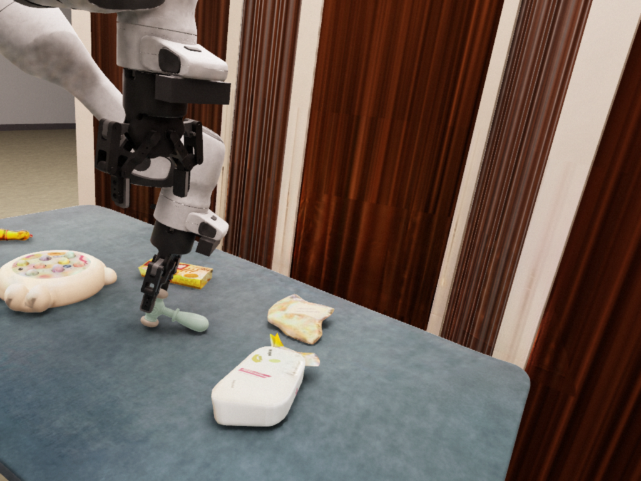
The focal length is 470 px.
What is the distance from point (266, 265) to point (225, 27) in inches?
34.48

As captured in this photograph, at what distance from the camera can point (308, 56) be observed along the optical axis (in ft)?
4.17

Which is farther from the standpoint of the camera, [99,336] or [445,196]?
[445,196]

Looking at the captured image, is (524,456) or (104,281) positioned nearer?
(104,281)

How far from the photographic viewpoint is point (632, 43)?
85.8cm

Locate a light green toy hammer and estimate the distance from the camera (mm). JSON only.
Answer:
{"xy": [196, 324], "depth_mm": 890}

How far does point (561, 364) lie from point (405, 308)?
0.68 m

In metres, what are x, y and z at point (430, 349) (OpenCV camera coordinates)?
(0.226, 0.225, 0.961)

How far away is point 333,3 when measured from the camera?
1.23 metres

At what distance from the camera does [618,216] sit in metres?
0.93

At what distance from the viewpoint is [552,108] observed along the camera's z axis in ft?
3.32

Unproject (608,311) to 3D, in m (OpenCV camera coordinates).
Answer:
(0.597, 0.148, 0.971)

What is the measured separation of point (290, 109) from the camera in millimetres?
1337

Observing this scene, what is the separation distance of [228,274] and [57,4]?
76.9 centimetres

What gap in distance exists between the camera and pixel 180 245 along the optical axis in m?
0.83

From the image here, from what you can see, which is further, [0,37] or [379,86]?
[379,86]

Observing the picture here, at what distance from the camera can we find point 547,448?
110.4 cm

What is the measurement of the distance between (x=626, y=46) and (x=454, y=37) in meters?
0.60
